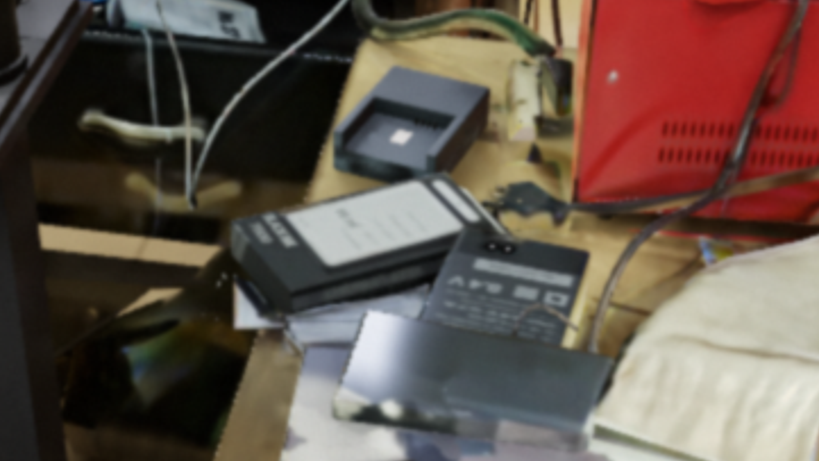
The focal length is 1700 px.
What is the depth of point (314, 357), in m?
0.802
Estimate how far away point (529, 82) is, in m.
1.002
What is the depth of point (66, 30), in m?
1.108
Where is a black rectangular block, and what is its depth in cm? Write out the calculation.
Position in the image: (364, 246)
Endpoints: (247, 273), (494, 216)
Apparent size = √((494 − 247)² + (273 − 216)²) = 253 px
True size ≈ 14.3 cm
Distance from the camera = focal length × true size ÷ apparent size = 1700 × 14.3 ÷ 253 = 96.1 cm
